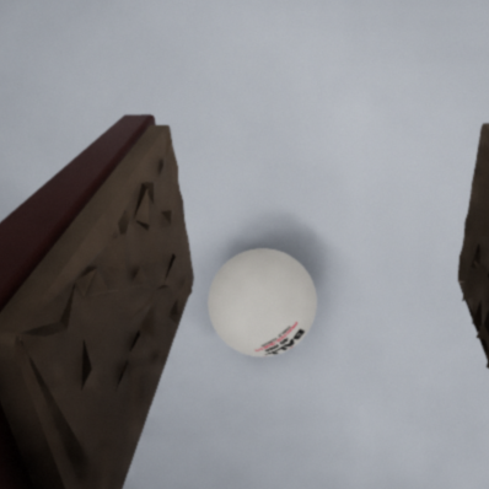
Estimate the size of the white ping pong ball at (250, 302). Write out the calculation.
Actual size ≈ 3.9 cm
Endpoints: (207, 302), (316, 302)
Size in the image = 316 − 207 = 109 px
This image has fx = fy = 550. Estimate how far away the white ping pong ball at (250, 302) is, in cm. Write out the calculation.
Depth = focal length × actual size / size in the image = 550 × 3.9 / 109 = 19.7 cm
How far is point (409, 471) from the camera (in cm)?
25.3
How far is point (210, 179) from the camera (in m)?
0.210
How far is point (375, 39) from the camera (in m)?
0.195
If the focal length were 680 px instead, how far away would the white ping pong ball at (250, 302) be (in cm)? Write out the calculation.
Depth = focal length × actual size / size in the image = 680 × 3.9 / 109 = 24.3 cm
